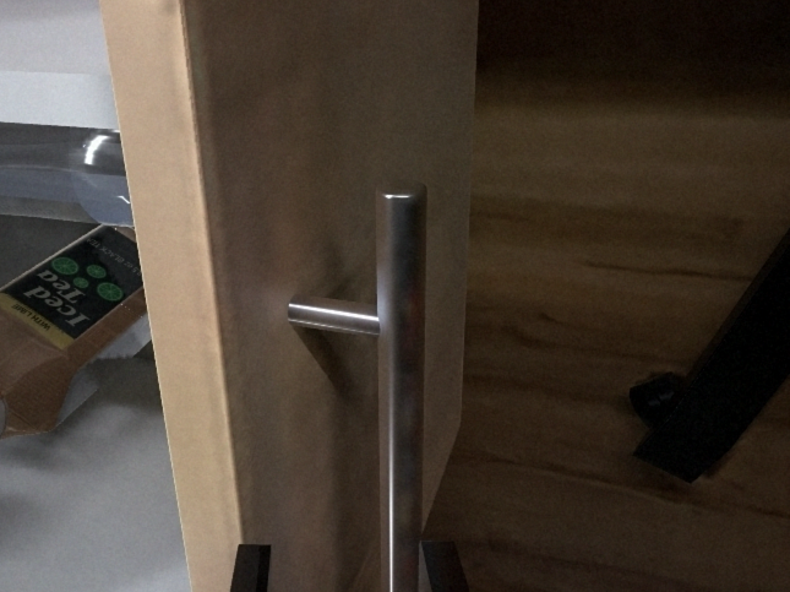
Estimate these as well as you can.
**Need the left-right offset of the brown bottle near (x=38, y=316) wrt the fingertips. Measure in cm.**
left: 14.8 cm

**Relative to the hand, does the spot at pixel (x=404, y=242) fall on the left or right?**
right

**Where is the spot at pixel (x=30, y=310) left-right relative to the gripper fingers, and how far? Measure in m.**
left: 0.153 m

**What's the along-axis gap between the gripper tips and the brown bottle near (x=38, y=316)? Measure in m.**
0.234 m

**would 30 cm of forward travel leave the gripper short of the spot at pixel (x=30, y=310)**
no

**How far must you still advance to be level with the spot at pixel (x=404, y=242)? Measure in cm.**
2.3 cm

